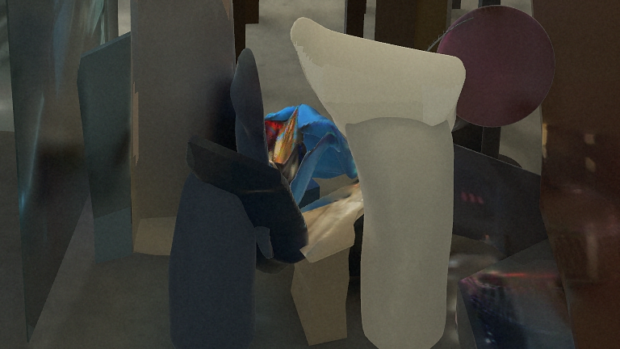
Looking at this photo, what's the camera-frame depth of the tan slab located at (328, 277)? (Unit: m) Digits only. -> 4.54
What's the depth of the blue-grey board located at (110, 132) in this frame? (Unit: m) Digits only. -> 4.64
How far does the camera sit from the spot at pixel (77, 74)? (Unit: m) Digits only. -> 4.53
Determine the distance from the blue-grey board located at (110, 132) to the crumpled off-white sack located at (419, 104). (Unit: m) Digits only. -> 0.64
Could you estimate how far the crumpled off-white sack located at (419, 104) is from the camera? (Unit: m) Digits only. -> 4.48
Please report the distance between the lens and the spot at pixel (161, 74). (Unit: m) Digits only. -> 4.47
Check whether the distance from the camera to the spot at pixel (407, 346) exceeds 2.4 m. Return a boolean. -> True
